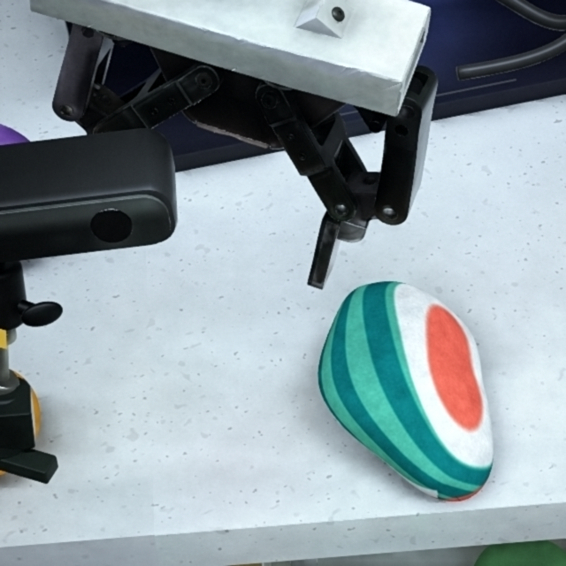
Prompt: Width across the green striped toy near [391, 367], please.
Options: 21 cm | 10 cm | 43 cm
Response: 10 cm

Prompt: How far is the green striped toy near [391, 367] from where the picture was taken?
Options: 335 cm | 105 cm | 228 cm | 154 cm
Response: 105 cm

